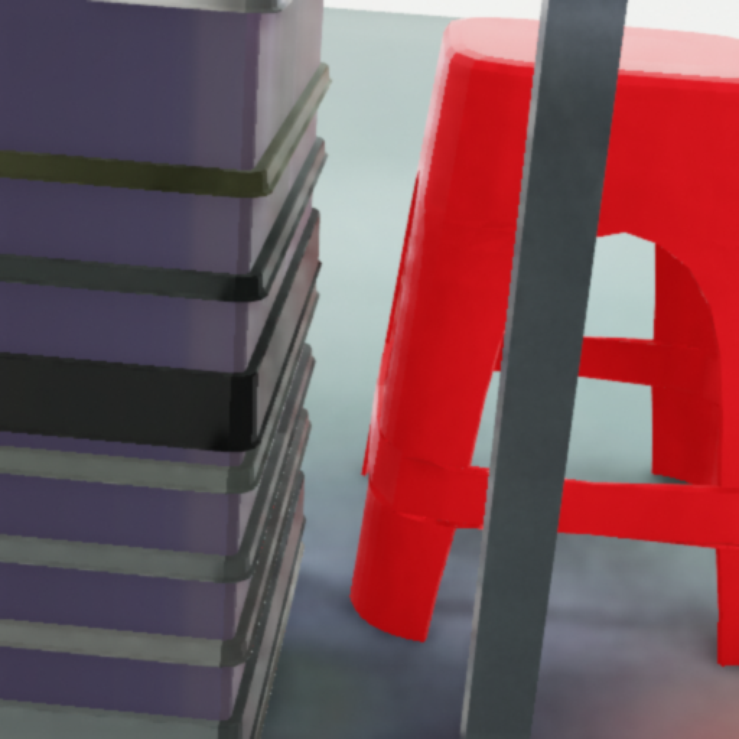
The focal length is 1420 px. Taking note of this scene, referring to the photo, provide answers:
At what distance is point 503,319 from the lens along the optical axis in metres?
1.030

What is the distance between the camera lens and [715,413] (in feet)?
4.443

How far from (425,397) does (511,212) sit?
0.153 metres

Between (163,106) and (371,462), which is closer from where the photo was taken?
(163,106)

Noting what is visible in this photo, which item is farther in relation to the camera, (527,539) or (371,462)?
(371,462)

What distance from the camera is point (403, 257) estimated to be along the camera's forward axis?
1259mm

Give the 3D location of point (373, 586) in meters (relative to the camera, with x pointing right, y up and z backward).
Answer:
(0.003, -0.170, -1.116)

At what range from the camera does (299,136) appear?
85.2 centimetres

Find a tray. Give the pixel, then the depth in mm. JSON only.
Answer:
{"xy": [119, 178], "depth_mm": 717}

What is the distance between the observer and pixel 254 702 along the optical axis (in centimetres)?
90.4

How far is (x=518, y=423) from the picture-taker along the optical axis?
0.847m

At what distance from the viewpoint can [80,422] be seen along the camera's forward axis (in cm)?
76.7

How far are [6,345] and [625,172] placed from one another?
46.0cm

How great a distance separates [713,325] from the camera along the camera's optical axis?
3.369ft

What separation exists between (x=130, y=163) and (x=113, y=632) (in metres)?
0.276

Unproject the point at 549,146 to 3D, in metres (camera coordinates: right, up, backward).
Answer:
(0.099, 0.123, -0.787)

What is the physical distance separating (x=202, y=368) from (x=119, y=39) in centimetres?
17.6

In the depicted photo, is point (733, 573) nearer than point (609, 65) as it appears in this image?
No
